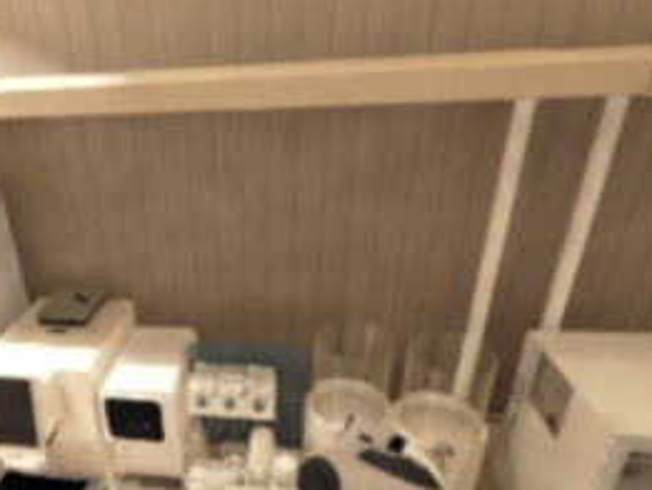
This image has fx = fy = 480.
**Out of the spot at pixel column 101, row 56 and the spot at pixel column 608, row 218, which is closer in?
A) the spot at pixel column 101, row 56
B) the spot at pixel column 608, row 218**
A) the spot at pixel column 101, row 56

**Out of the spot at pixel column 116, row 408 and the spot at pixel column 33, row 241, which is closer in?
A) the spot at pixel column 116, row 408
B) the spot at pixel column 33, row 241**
A) the spot at pixel column 116, row 408

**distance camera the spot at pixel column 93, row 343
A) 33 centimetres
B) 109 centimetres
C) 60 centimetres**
B) 109 centimetres

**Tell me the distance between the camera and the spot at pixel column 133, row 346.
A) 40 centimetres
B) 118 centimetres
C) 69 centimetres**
B) 118 centimetres

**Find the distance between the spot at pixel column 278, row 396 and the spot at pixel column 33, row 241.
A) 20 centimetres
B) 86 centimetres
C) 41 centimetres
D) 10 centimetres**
B) 86 centimetres

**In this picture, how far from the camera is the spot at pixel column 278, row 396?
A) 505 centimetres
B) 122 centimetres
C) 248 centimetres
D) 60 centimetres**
B) 122 centimetres

